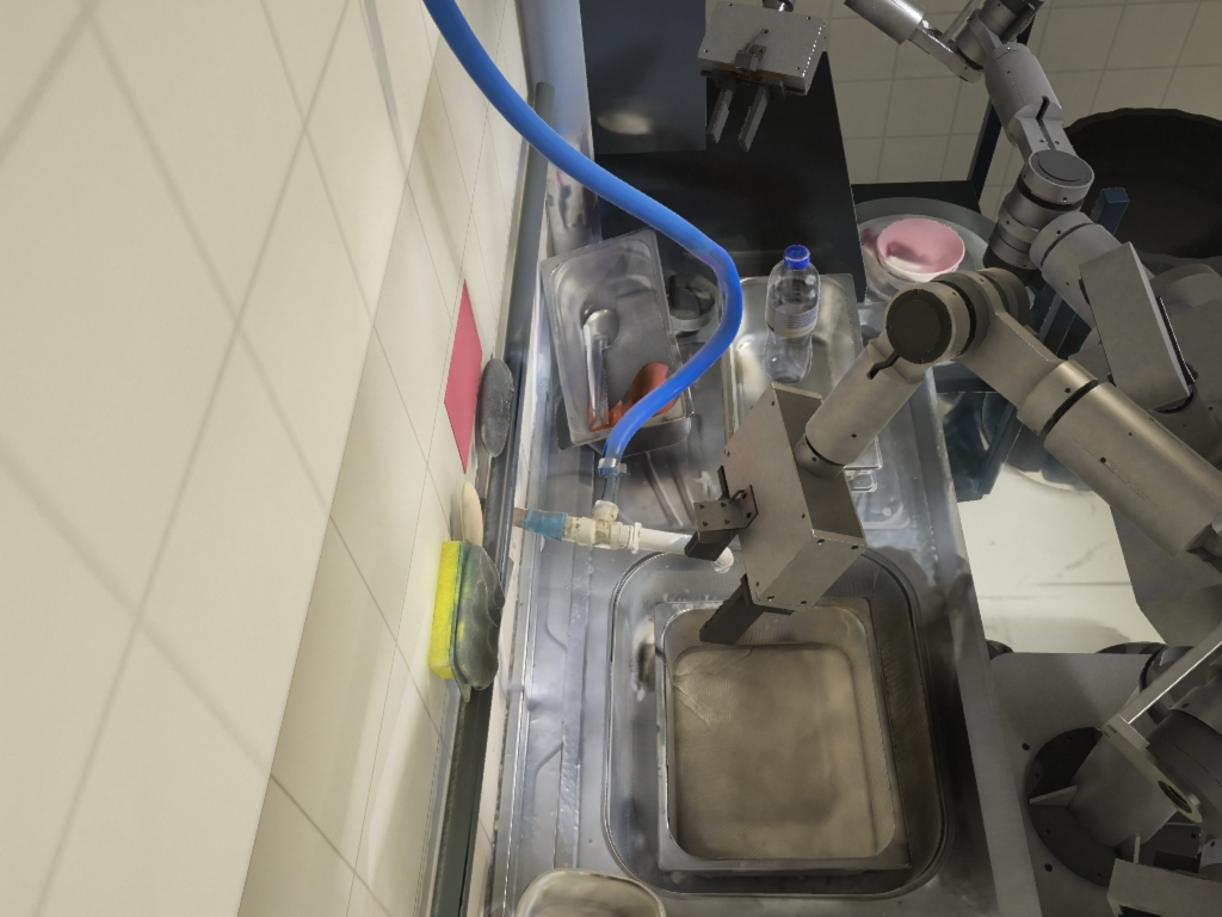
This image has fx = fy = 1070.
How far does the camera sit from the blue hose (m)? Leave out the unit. 0.85
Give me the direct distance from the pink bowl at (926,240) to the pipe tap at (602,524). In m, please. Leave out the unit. 1.40
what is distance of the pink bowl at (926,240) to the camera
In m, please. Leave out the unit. 2.16
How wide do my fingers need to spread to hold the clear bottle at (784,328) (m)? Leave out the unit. 0.06
